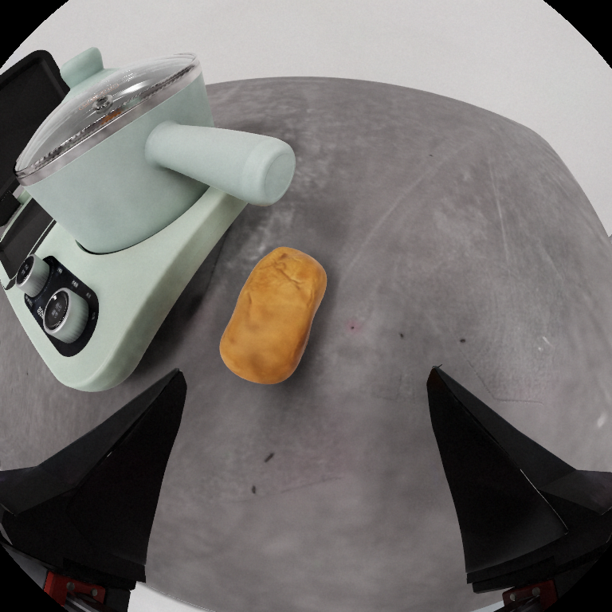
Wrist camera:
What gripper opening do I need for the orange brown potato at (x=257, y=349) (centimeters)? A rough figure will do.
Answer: 4 cm.
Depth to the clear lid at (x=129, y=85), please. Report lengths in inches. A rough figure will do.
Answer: 3 in.
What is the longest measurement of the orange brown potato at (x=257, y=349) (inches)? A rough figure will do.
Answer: 3 in.
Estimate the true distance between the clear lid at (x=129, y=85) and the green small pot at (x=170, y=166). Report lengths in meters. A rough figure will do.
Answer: 0.06 m.
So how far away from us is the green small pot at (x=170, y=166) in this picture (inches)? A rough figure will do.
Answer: 5 in.
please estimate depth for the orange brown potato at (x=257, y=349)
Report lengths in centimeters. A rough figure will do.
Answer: 13 cm.
